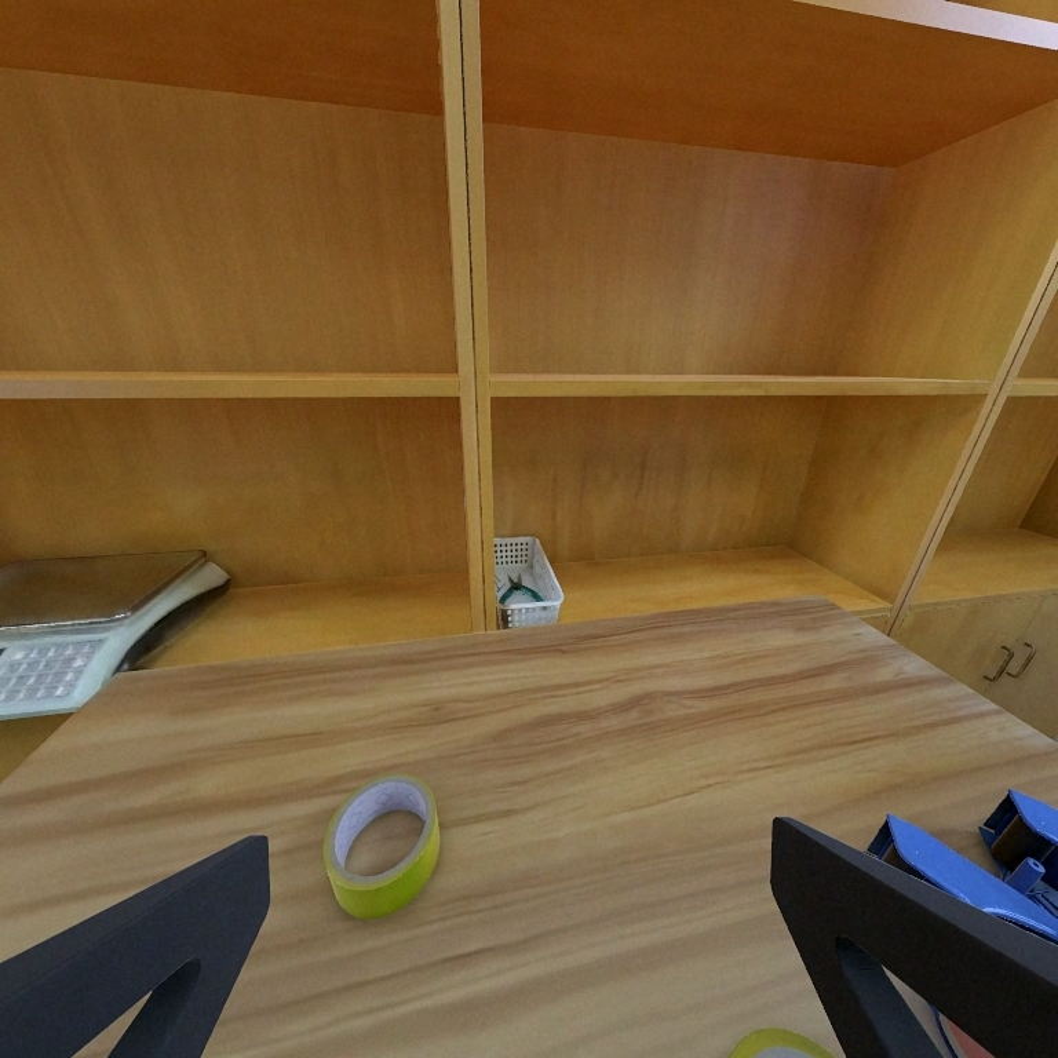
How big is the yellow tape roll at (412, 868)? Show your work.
True span ≈ 9.7 cm
Opposite edges: (324, 845), (439, 845)
Apparent span = 439 - 324 = 115 px
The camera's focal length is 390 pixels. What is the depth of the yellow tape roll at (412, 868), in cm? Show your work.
Distance = focal length · true span / apparent span = 390 · 9.7 / 115 = 32.9 cm
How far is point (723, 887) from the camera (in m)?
0.344
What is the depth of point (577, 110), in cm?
60.5
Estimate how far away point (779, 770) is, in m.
0.443
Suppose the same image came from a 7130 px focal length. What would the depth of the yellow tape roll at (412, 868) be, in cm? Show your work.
Distance = focal length · true span / apparent span = 7130 · 9.7 / 115 = 601.4 cm
